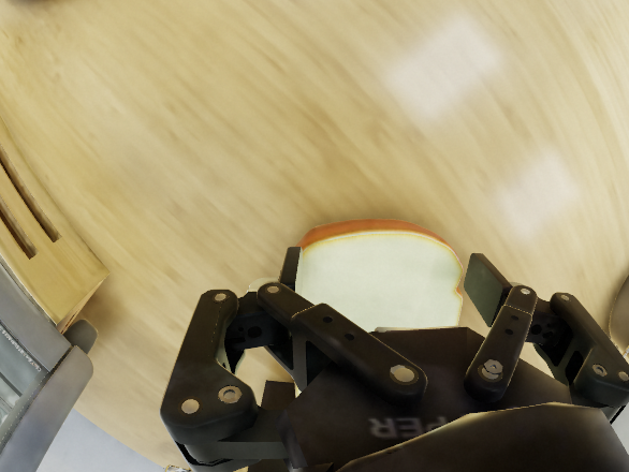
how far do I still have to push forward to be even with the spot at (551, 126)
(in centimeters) That'd be 1.6 centimeters.
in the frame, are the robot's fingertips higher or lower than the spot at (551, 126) The robot's fingertips are lower in the frame.
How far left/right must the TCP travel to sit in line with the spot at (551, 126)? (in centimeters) I'd say 10.4 centimeters right.
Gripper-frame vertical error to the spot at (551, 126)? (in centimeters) Shift 7.8 centimeters up.
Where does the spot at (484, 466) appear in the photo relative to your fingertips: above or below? In the photo, the spot at (484, 466) is below the fingertips.
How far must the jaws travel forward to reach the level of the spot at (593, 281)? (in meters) Around 0.016 meters to go.
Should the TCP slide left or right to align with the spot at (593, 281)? For the spot at (593, 281), it's right.
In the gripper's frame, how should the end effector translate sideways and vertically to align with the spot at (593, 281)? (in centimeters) Go 18.2 centimeters right and 3.2 centimeters down.
